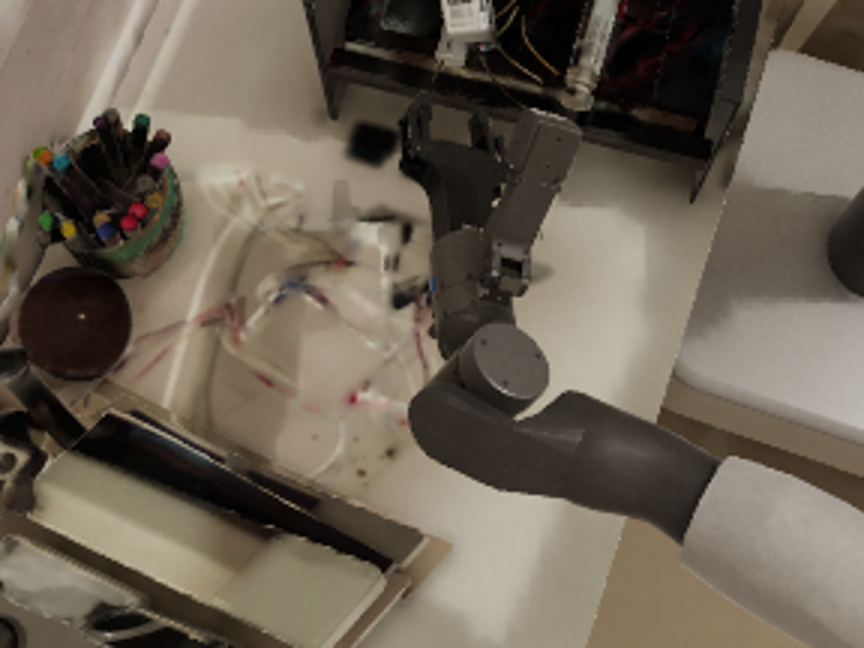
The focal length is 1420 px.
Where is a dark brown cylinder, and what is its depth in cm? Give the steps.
Pixel: (52, 328)
Endpoints: (33, 282), (116, 365)
Apparent size = sqrt((116 - 33)**2 + (365 - 282)**2) = 117 px
Real size ~ 10.1 cm
Distance from the camera = focal length * real size / apparent size = 1420 * 10.1 / 117 = 122.6 cm
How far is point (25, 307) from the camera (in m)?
1.21
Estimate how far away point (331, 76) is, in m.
1.25
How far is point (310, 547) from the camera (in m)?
1.09
